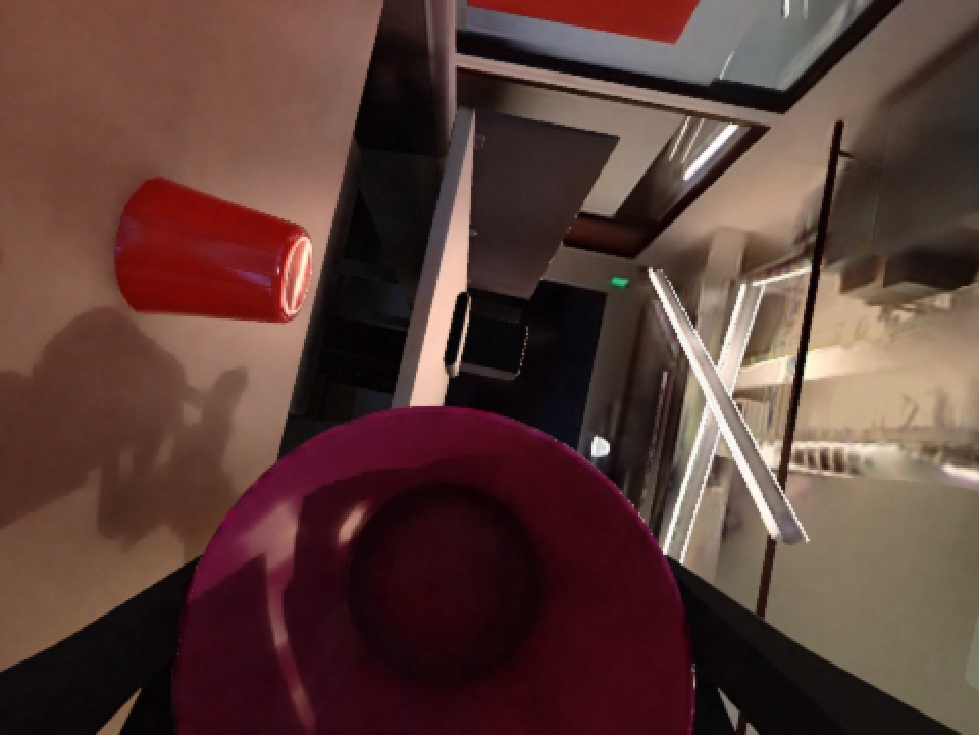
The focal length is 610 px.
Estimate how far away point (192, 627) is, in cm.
9.3
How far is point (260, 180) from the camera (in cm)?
46.4
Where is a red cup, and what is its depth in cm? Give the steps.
Location: (249, 268)
Edge pixels: (209, 318), (217, 196)
Size in pixels = sqrt((217 - 209)**2 + (318 - 196)**2) = 122 px
True size ~ 6.5 cm
Depth = focal length * true size / size in pixels = 610 * 6.5 / 122 = 32.5 cm
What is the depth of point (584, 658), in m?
0.125
